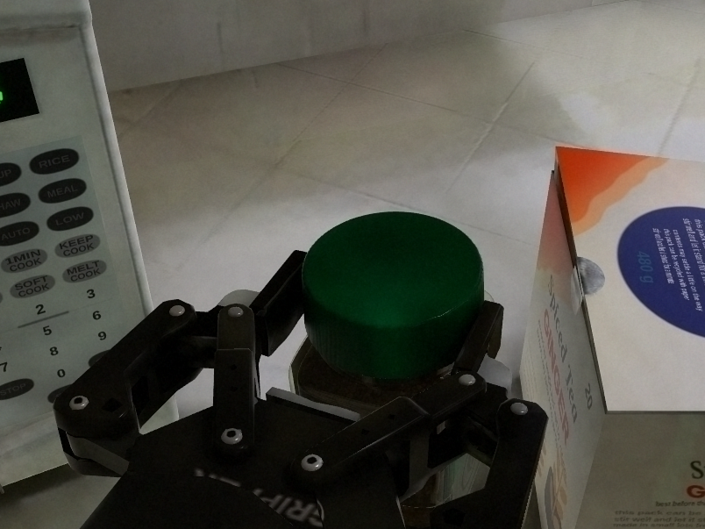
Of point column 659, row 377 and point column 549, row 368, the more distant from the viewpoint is point column 549, row 368.
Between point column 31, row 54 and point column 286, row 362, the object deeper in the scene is point column 286, row 362.
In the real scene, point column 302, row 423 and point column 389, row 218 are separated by 10.0 centimetres, point to point.
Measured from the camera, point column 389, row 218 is 34.7 centimetres away.
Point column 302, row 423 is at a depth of 27.5 centimetres.
